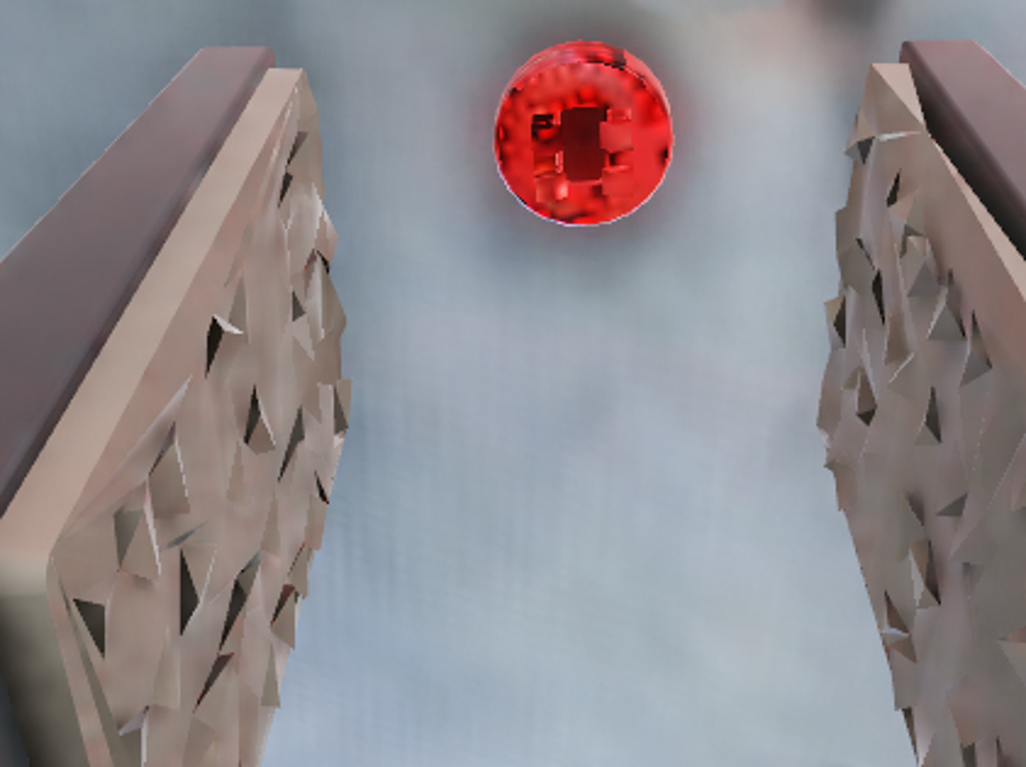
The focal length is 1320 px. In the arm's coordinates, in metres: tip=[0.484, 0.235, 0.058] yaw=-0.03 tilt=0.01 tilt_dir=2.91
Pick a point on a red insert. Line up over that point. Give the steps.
Red insert: pixel (642, 161)
Spot straight below the gripper: (582, 124)
Offset right in the image ≈ 0.004 m
Offset up in the image ≈ -0.001 m
Image right, in the arm's axes = (cos(yaw), sin(yaw)) = (cos(-0.03), sin(-0.03)) = (1.000, -0.030)
Image up, in the arm's axes = (-sin(yaw), cos(yaw)) = (0.030, 1.000)
Move = offset right * image right + offset up * image up = 0.004 * (1.000, -0.030) + (-0.001) * (0.030, 1.000) = (0.004, -0.001) m
Goal = tip + move = (0.484, 0.235) + (0.004, -0.001) = (0.488, 0.234) m
Distance to move = sqrt(0.004^2 + (-0.001)^2) = 0.004 m
Lined up to begin with (within 0.02 m)? 0.004 < 0.02, so yes
